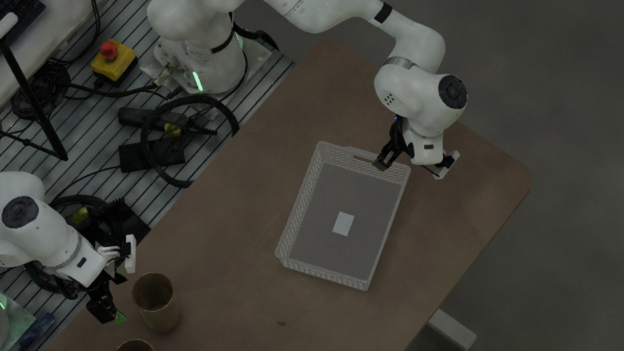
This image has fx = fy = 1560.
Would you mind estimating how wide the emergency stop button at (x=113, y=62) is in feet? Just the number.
0.3
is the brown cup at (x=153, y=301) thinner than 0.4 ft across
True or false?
True.
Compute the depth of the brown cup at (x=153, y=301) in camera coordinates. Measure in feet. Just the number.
10.8
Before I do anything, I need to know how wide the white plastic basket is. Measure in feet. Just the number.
0.7
